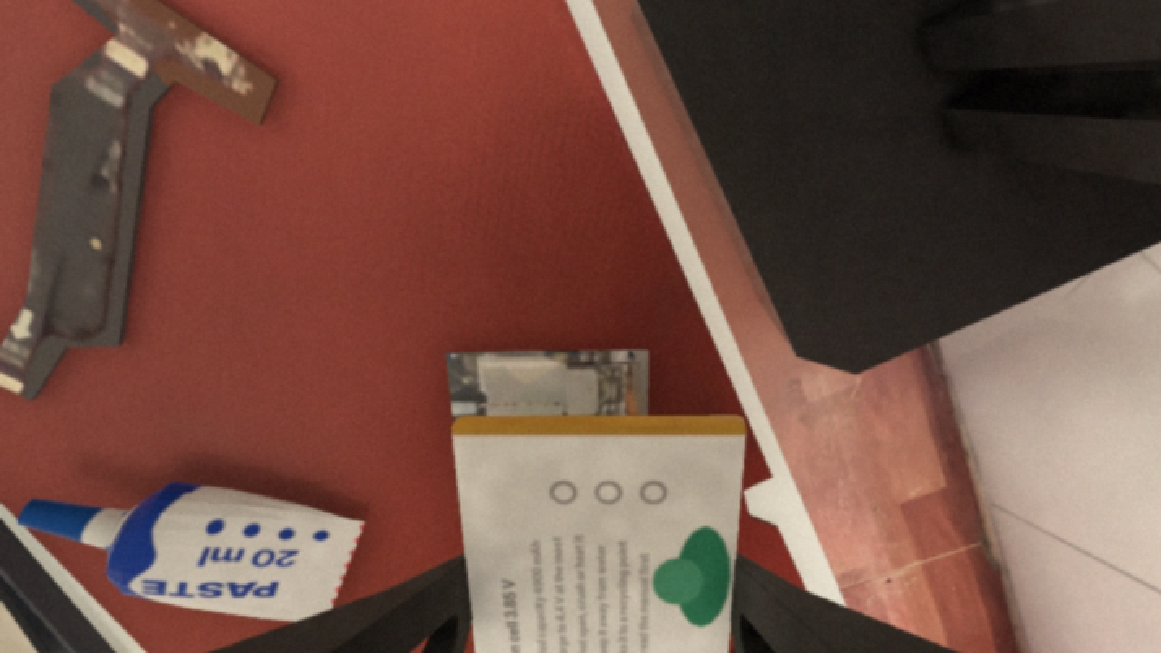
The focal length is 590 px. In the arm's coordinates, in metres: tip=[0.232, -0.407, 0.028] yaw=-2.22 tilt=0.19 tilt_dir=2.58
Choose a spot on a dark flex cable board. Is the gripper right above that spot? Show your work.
Dark flex cable board: at (86, 216)
Going straight down, the gripper lands at: (603, 495)
Offset right in the image ≈ -0.125 m
Offset up in the image ≈ 0.085 m
Image right, in the arm's axes = (cos(yaw), sin(yaw)) = (cos(-2.22), sin(-2.22)) = (-0.605, -0.797)
Image up, in the arm's axes = (-sin(yaw), cos(yaw)) = (0.797, -0.605)
Move = offset right · image right + offset up · image up = -0.125 · (-0.605, -0.797) + 0.085 · (0.797, -0.605) = (0.143, 0.048) m
Goal = tip + move = (0.232, -0.407) + (0.143, 0.048) = (0.375, -0.359) m
Distance to move = √(0.143² + 0.048²) = 0.151 m
Lined up (within 0.02 m)? 0.151 ≥ 0.02, so no
